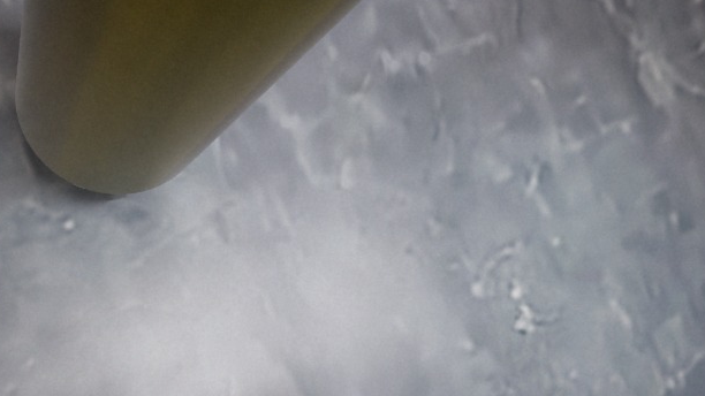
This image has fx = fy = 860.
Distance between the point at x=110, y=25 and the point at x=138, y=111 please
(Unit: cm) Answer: The direct distance between the point at x=110, y=25 and the point at x=138, y=111 works out to 4.0 centimeters.
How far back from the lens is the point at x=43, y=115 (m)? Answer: The distance between the lens and the point at x=43, y=115 is 0.239 meters.
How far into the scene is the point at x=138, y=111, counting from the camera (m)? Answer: From where the picture was taken, the point at x=138, y=111 is about 0.194 meters away.
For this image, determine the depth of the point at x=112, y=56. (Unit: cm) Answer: In camera coordinates, the point at x=112, y=56 has a depth of 16.9 centimeters.
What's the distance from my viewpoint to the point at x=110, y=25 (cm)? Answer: The point at x=110, y=25 appears at a camera distance of 15.6 centimeters.
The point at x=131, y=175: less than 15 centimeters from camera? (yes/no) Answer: No
